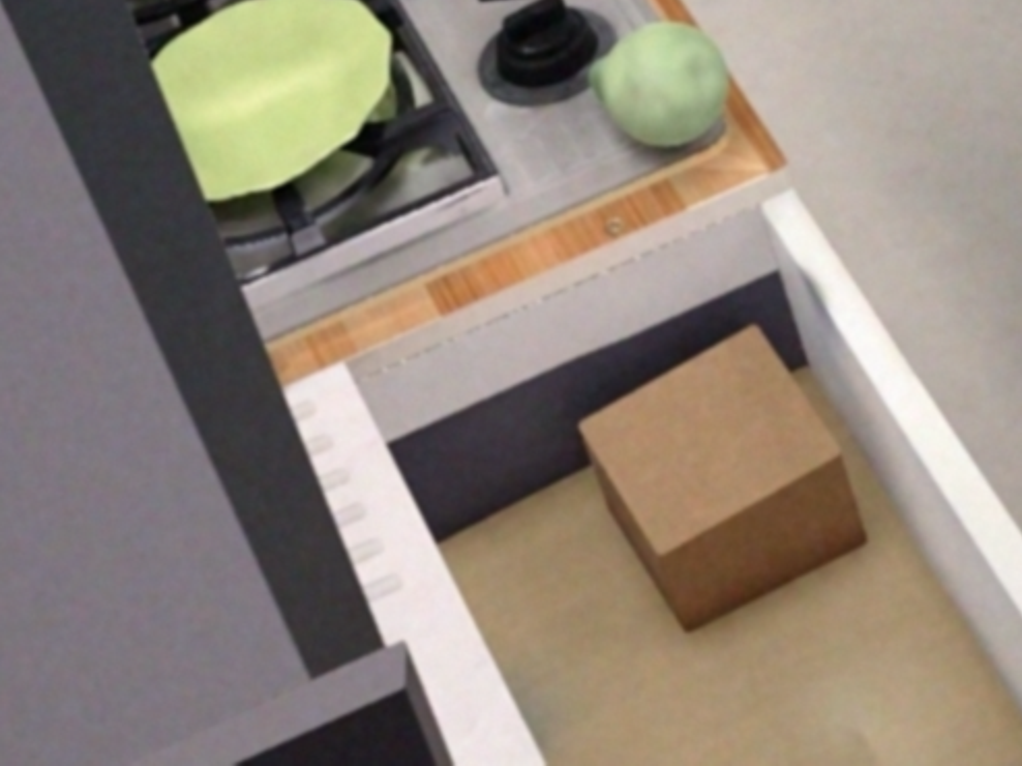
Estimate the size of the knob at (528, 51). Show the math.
Actual span ≈ 3.5 cm
Endpoints: (496, 69), (587, 20)
Span in the image = sqrt((587 - 496)^2 + (69 - 20)^2) = 103 px
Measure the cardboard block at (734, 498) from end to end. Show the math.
Actual span ≈ 8.1 cm
Endpoints: (665, 374), (783, 585)
Span in the image = sqrt((783 - 665)^2 + (585 - 374)^2) = 242 px
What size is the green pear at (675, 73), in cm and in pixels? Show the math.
Actual span ≈ 4.1 cm
Endpoints: (618, 123), (713, 41)
Span in the image = sqrt((713 - 618)^2 + (123 - 41)^2) = 125 px
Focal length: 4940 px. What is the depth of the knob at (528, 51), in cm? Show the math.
Distance = focal length * actual span / span in the image = 4940 * 3.5 / 103 = 167.9 cm
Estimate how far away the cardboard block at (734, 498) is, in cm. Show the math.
Distance = focal length * actual span / span in the image = 4940 * 8.1 / 242 = 165.3 cm
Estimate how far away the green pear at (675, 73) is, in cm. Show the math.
Distance = focal length * actual span / span in the image = 4940 * 4.1 / 125 = 162.0 cm
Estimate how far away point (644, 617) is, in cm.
162.0
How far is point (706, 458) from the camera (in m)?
1.607
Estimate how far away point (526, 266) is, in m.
1.625
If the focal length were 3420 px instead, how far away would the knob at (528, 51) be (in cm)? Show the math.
Distance = focal length * actual span / span in the image = 3420 * 3.5 / 103 = 116.2 cm
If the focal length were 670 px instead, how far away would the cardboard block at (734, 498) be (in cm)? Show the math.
Distance = focal length * actual span / span in the image = 670 * 8.1 / 242 = 22.4 cm
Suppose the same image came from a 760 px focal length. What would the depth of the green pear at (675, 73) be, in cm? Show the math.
Distance = focal length * actual span / span in the image = 760 * 4.1 / 125 = 24.9 cm
